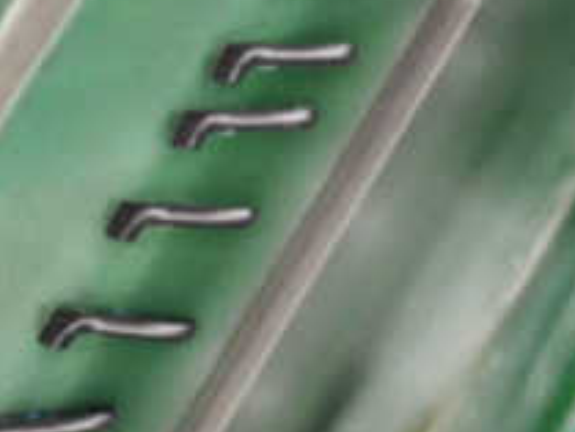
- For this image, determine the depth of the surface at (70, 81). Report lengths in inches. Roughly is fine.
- 34 inches
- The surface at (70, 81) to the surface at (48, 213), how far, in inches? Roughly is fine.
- 5 inches
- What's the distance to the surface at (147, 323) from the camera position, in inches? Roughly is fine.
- 34 inches
